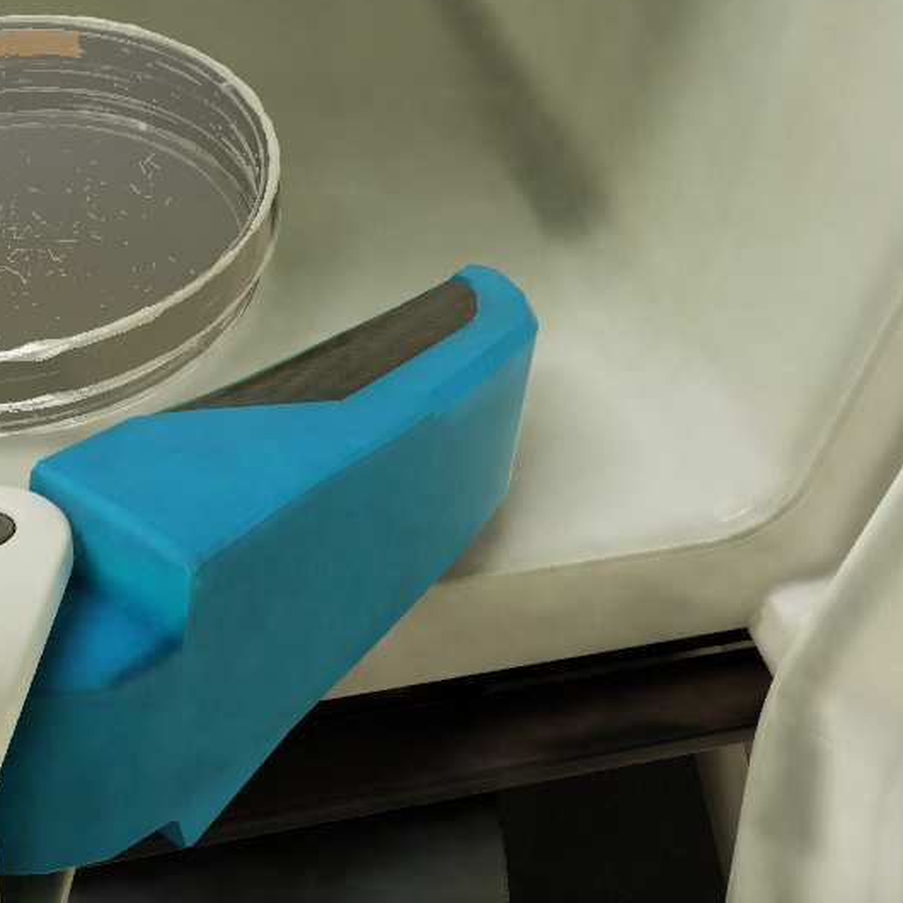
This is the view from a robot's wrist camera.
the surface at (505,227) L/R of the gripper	Right
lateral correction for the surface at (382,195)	Right: 2 inches
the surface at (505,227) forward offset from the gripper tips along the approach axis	2 inches
